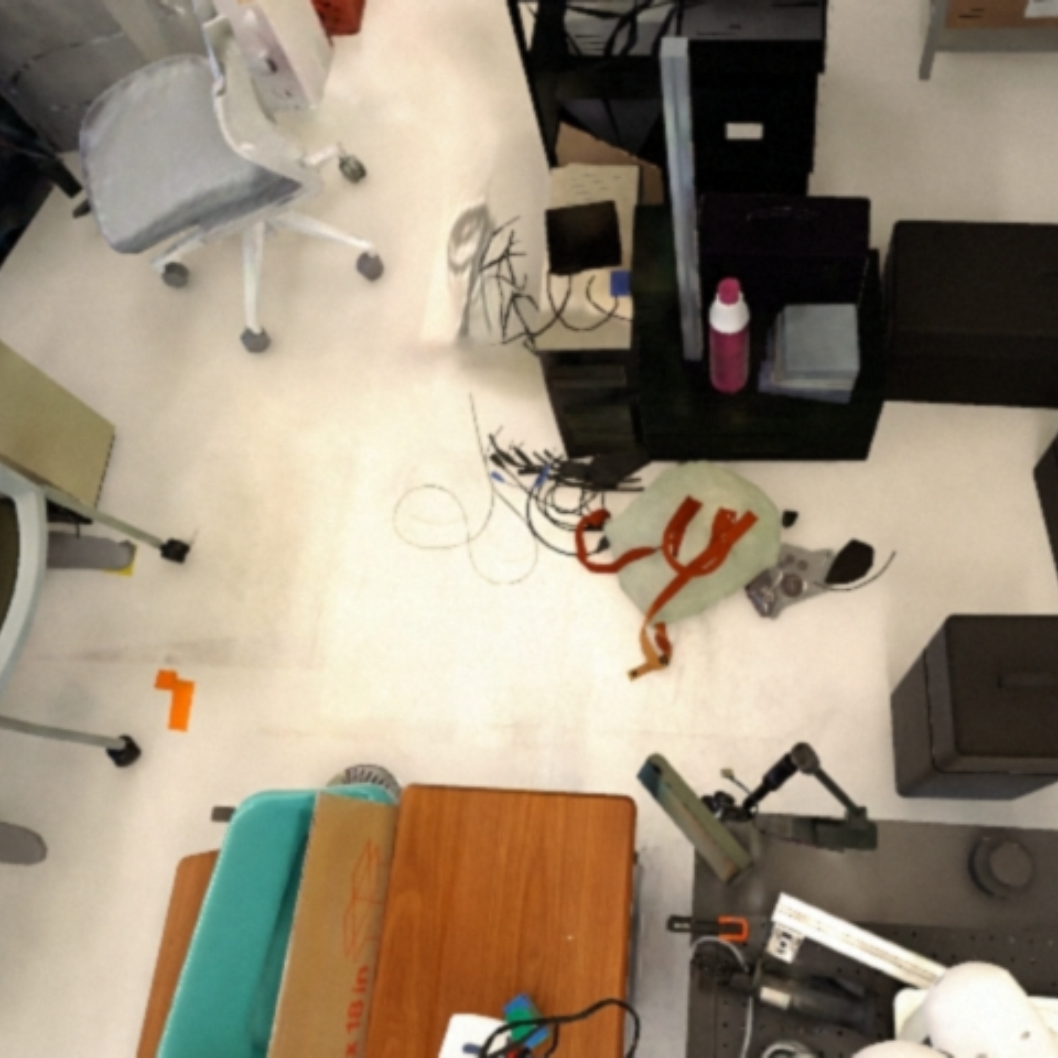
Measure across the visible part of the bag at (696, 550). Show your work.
True size ≈ 40.4 cm
Opposite edges: (624, 592), (775, 504)
Size in pixels = √((775 − 624)² + (592 − 504)²) = 175 px
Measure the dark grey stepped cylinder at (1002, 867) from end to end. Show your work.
True size ≈ 8.7 cm
Opposite edges: (968, 867), (1035, 867)
Size in pixels = 1035 − 968 = 67 px
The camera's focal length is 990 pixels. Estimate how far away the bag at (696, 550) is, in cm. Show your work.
Depth = focal length × true size ÷ size in pixels = 990 × 40.4 ÷ 175 = 228.5 cm
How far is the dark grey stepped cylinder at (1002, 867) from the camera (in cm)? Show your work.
Depth = focal length × true size ÷ size in pixels = 990 × 8.7 ÷ 67 = 128.6 cm
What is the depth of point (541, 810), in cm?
141.9
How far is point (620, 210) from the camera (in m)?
2.102
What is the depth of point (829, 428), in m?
2.159
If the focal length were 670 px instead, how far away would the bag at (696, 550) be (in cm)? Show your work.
Depth = focal length × true size ÷ size in pixels = 670 × 40.4 ÷ 175 = 154.7 cm
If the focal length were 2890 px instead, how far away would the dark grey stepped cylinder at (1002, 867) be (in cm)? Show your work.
Depth = focal length × true size ÷ size in pixels = 2890 × 8.7 ÷ 67 = 375.3 cm
